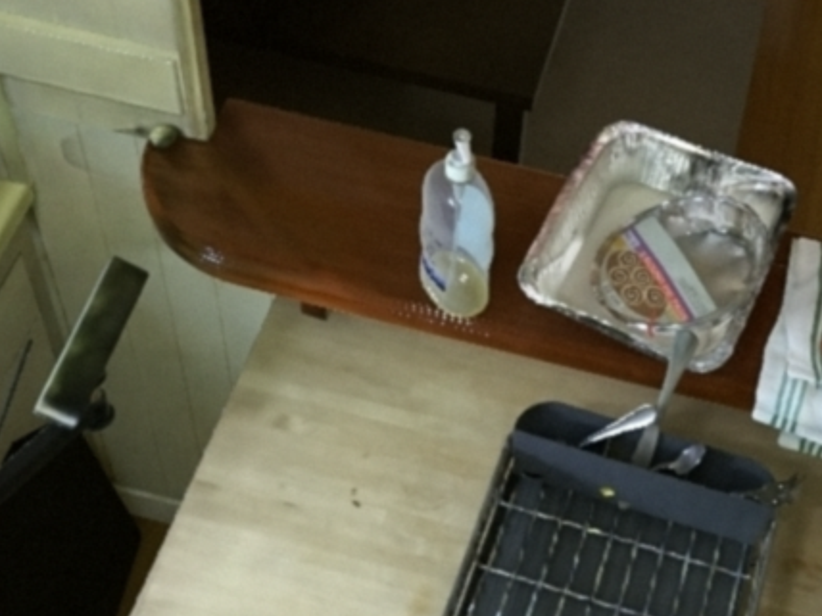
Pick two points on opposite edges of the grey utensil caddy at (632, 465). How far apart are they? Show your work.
True span ≈ 30.2 cm
Edges: (512, 430), (775, 508)
Apparent span = √((775 - 512)² + (508 - 430)²) = 274 px
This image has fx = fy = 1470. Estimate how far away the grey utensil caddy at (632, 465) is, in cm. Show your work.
Depth = focal length · true span / apparent span = 1470 · 30.2 / 274 = 162.0 cm
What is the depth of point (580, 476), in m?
1.683
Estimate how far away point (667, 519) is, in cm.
170.5
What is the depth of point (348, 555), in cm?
170.3
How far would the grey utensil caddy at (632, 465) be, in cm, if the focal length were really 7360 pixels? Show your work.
Depth = focal length · true span / apparent span = 7360 · 30.2 / 274 = 811.2 cm
